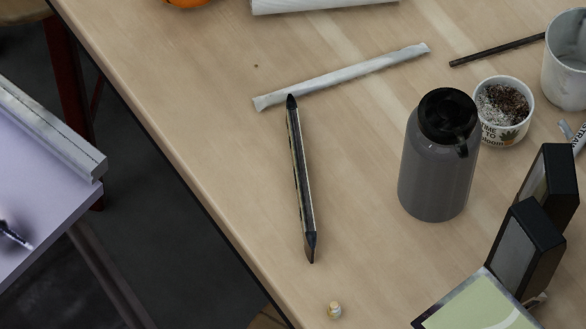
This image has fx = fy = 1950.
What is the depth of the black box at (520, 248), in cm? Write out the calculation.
Real size ~ 8.1 cm
Edges: (495, 237), (558, 265)
Size in the image = sqrt((558 - 495)**2 + (265 - 237)**2) = 69 px
Depth = focal length * real size / size in the image = 1950 * 8.1 / 69 = 228.9 cm
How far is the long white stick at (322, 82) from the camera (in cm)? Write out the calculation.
Real size ~ 24.5 cm
Edges: (254, 105), (427, 47)
Size in the image = sqrt((427 - 254)**2 + (105 - 47)**2) = 182 px
Depth = focal length * real size / size in the image = 1950 * 24.5 / 182 = 262.5 cm
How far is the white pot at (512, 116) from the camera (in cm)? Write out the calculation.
Real size ~ 9.2 cm
Edges: (497, 75), (513, 144)
Size in the image = sqrt((513 - 497)**2 + (144 - 75)**2) = 71 px
Depth = focal length * real size / size in the image = 1950 * 9.2 / 71 = 252.7 cm
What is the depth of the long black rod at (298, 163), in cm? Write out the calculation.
Real size ~ 23.0 cm
Edges: (288, 93), (313, 263)
Size in the image = sqrt((313 - 288)**2 + (263 - 93)**2) = 172 px
Depth = focal length * real size / size in the image = 1950 * 23.0 / 172 = 260.8 cm
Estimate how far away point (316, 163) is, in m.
2.516
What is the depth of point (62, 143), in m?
2.566
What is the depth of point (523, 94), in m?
2.521
